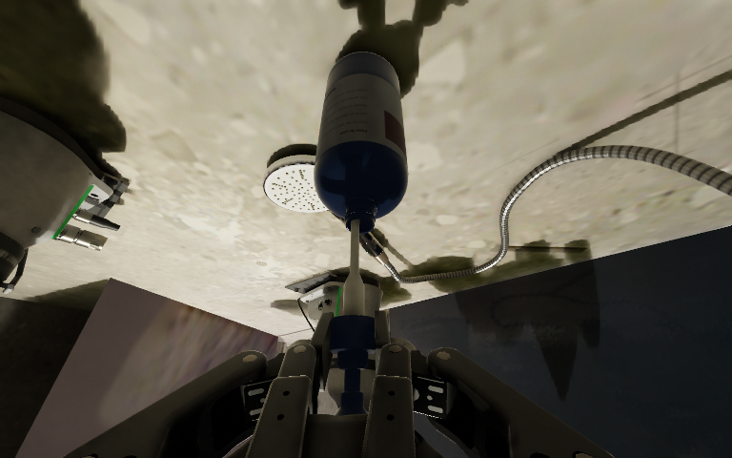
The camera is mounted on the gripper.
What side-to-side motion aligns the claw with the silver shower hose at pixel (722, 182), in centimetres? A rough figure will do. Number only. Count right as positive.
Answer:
30
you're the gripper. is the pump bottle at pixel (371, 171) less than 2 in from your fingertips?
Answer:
No.
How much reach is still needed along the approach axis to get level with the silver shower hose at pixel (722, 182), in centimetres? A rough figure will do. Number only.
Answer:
8
